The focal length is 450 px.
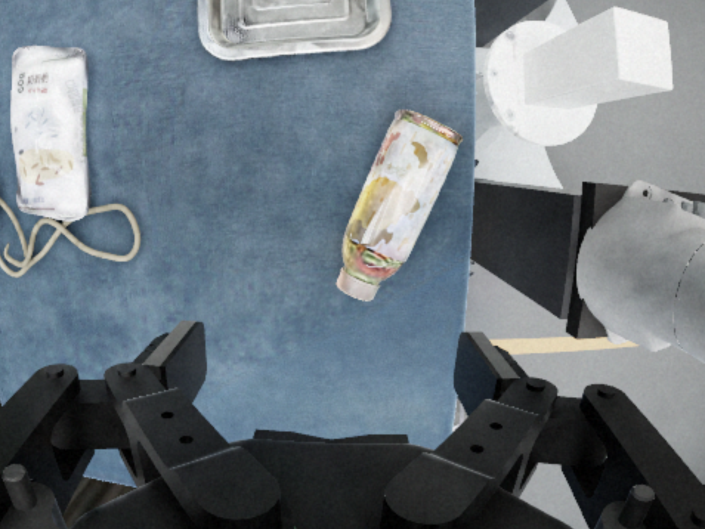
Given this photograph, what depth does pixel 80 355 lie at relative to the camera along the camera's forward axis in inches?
17.43

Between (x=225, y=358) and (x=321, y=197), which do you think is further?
(x=225, y=358)

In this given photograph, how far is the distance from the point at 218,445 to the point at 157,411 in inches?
0.64

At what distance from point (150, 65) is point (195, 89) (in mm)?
58

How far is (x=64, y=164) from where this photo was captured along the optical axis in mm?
371

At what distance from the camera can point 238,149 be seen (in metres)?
0.41

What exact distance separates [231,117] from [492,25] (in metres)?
0.76

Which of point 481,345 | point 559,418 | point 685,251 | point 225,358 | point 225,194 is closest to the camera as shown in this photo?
point 559,418

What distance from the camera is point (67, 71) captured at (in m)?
0.35

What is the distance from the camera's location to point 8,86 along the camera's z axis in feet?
1.22

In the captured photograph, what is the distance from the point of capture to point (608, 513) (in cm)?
6.6

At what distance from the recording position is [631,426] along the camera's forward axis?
0.08 meters

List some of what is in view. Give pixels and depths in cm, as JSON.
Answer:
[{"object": "beige rope", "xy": [25, 263], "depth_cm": 40.2}, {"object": "white snack bag", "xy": [64, 191], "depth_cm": 38.1}, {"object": "drink bottle", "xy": [405, 166], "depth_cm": 36.0}]

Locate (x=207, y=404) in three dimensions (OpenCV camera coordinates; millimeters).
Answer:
(-159, 156, 462)

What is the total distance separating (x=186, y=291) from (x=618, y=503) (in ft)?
1.40

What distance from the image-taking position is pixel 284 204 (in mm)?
421

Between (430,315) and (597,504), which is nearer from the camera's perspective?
(597,504)

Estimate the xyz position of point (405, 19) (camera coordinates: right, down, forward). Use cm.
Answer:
(5.3, -23.7, 38.8)
